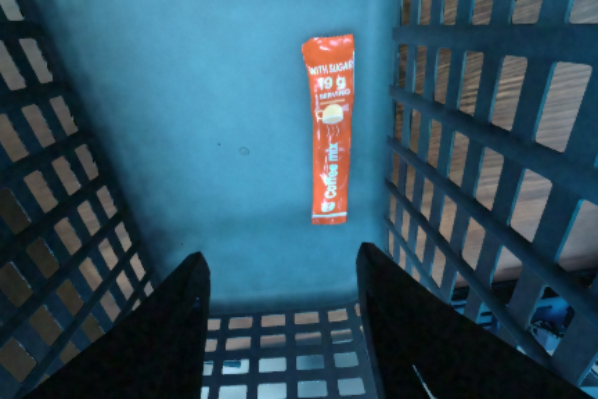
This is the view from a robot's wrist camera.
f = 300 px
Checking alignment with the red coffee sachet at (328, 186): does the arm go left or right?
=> Right.
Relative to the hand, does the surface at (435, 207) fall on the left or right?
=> Right.
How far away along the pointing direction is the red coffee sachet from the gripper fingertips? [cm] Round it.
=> 14 cm.
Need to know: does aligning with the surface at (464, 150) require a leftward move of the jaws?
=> No.
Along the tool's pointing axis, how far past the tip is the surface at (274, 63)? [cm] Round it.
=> 16 cm.
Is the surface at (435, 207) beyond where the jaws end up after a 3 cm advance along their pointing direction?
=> Yes.
